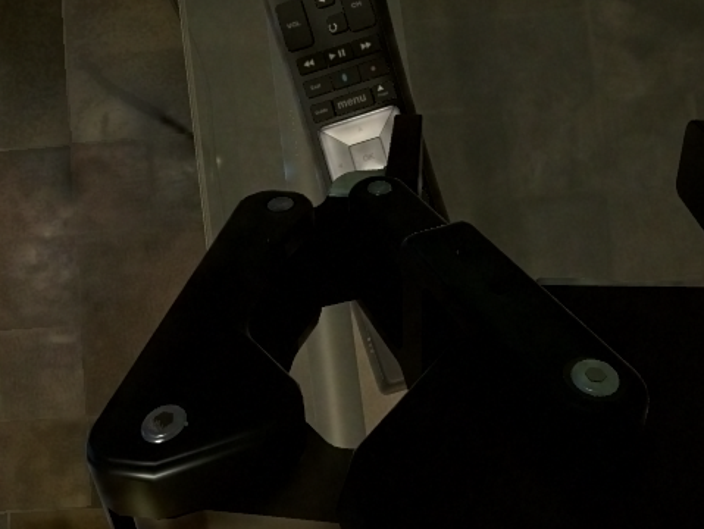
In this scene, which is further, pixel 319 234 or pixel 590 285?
pixel 319 234

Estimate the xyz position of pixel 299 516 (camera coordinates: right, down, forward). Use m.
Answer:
(-0.005, 0.027, 0.077)

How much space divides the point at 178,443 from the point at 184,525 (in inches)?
0.41

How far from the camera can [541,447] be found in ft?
0.238

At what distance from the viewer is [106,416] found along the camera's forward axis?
0.079 metres

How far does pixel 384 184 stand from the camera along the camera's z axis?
0.116m

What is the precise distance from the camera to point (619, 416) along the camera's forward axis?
2.66 inches

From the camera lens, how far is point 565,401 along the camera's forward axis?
7.0cm

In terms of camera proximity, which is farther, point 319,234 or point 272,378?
point 319,234

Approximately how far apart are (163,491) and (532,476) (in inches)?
1.57

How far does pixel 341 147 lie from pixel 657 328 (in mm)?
173

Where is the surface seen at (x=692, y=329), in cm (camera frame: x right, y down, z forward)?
(4.9, 0.9, 8.5)

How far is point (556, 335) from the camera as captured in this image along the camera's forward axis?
0.253ft

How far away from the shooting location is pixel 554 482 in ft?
0.226

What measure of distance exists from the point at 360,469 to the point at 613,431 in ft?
0.092

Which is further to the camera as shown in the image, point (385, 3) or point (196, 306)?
point (385, 3)

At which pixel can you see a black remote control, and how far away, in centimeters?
(329,12), 23.5 centimeters

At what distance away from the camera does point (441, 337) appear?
0.104m
